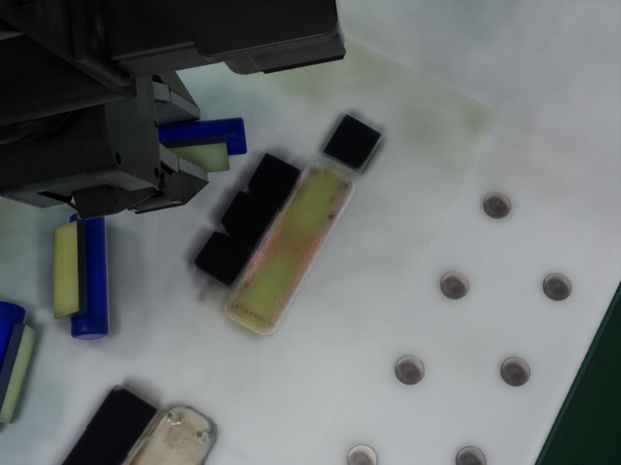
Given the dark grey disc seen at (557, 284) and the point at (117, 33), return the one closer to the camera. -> the point at (117, 33)
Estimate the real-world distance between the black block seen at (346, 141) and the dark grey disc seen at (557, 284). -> 5.5 inches
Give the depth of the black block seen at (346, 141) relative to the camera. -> 20.3 inches
